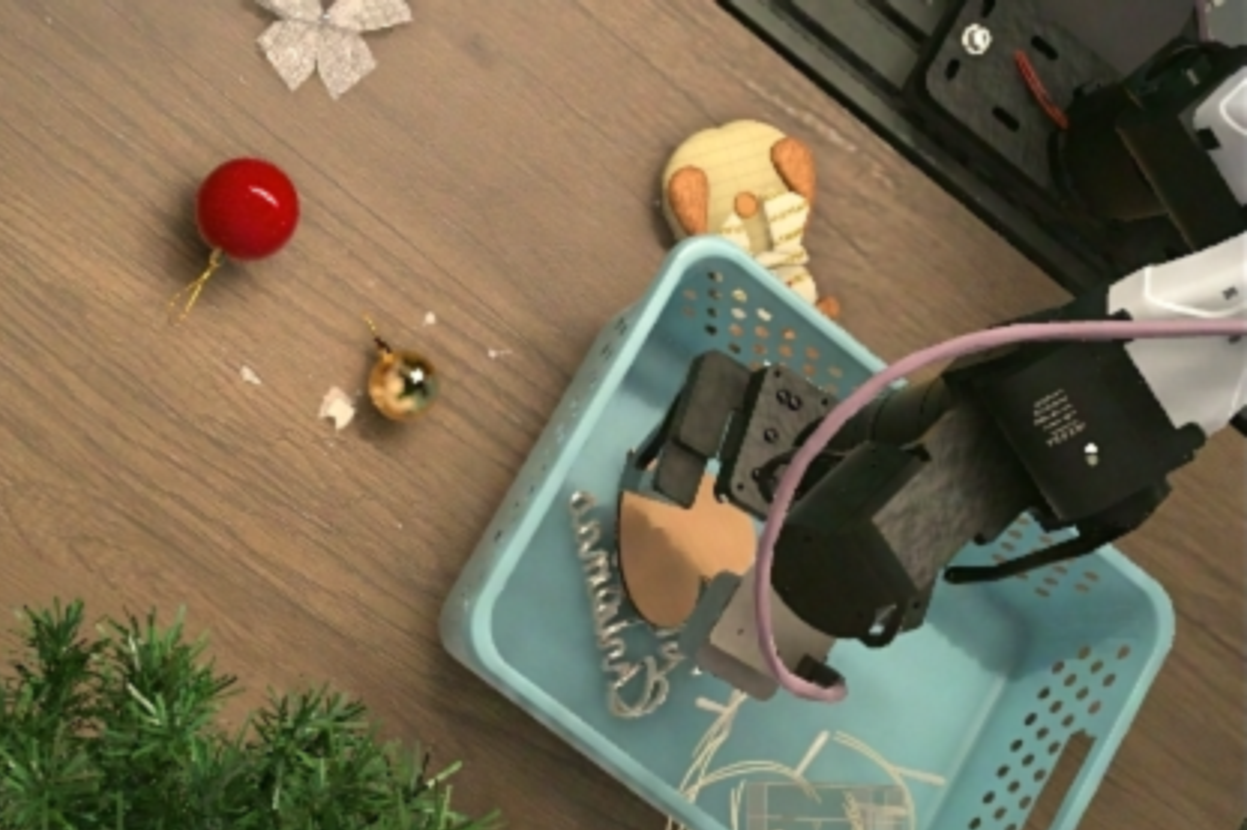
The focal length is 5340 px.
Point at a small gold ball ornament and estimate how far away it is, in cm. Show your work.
Location: (406, 382)
Edge pixels: (372, 375), (440, 385)
Size in pixels = sqrt((440 - 372)^2 + (385 - 375)^2) = 69 px
Real size ≈ 2.9 cm
Depth = focal length * real size / size in pixels = 5340 * 2.9 / 69 = 224.4 cm
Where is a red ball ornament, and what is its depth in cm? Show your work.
Location: (238, 217)
Edge pixels: (247, 155), (247, 262)
Size in pixels = 262 - 155 = 107 px
Real size ≈ 4.5 cm
Depth = focal length * real size / size in pixels = 5340 * 4.5 / 107 = 224.6 cm
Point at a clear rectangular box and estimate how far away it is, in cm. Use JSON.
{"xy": [843, 822], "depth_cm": 237.0}
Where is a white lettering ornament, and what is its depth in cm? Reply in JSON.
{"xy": [657, 675], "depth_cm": 234.4}
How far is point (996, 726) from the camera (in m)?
2.42
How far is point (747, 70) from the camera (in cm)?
239.2
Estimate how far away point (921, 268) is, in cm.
243.0
